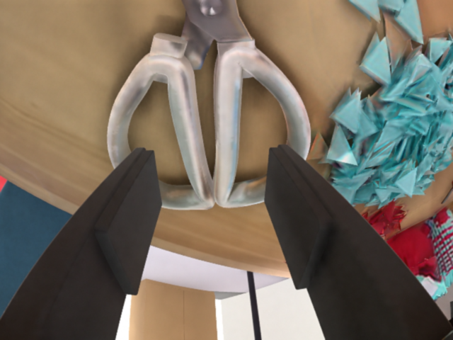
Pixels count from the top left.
Query: If the gripper moves 0.03 m in the direction it points, is it still short of point [94, 20], or not?
[A] No [B] Yes
Result: A
Query: The gripper should point straight at the turquoise paper triangle at [437, 47]. How far must it move in each in-plane direction?
[A] left 0.113 m, up 0.065 m [B] left 0.113 m, down 0.065 m [C] right 0.113 m, down 0.065 m [D] right 0.113 m, up 0.065 m
Result: D
Query: What is the current distance between the fingertips and the scissors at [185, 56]?
[A] 0.090 m [B] 0.185 m [C] 0.044 m
Result: C
Query: Point [209, 62]: how far in front of the fingers, along the direction the hand points?
[A] 0.033 m [B] 0.018 m
Result: B
Query: am I lined up on point [62, 48] to within 0.03 m
[A] No [B] Yes
Result: A
Query: what's the in-plane offset to point [209, 62] from the tool tip's line
[A] left 0.000 m, down 0.039 m [B] left 0.000 m, up 0.039 m
Result: B
